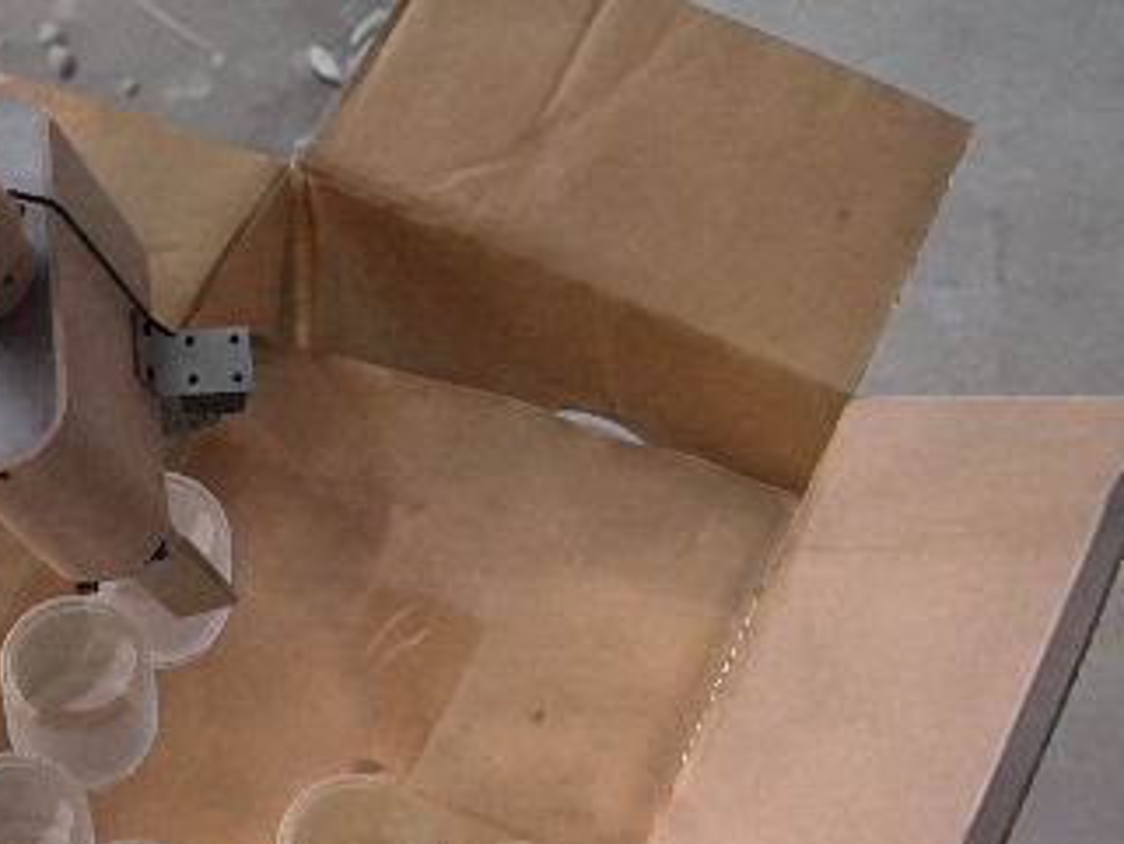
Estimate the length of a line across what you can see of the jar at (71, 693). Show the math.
Actual span ~ 6.0 cm
Edges: (3, 693), (156, 693)
Apparent span = 156 - 3 = 153 px
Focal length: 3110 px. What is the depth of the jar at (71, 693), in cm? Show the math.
Distance = focal length * actual span / apparent span = 3110 * 6.0 / 153 = 122.0 cm
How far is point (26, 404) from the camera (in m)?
1.02
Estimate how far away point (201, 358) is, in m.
1.11
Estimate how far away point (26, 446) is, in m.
1.02
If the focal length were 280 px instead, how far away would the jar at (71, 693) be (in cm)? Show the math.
Distance = focal length * actual span / apparent span = 280 * 6.0 / 153 = 11.0 cm
